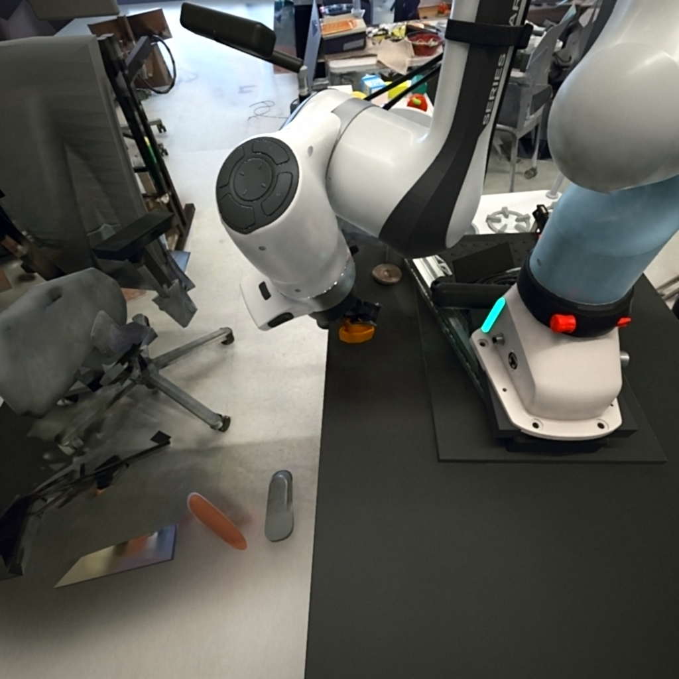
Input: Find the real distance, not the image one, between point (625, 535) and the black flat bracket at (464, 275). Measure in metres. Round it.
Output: approx. 0.44 m
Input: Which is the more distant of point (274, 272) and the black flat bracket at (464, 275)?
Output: the black flat bracket at (464, 275)
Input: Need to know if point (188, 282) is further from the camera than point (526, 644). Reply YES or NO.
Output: YES
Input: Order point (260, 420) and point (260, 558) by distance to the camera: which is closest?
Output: point (260, 558)
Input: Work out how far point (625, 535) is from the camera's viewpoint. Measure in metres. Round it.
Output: approx. 0.47 m
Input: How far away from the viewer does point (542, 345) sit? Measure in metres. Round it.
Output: approx. 0.46 m
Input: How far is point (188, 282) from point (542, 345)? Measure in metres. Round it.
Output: approx. 1.01 m
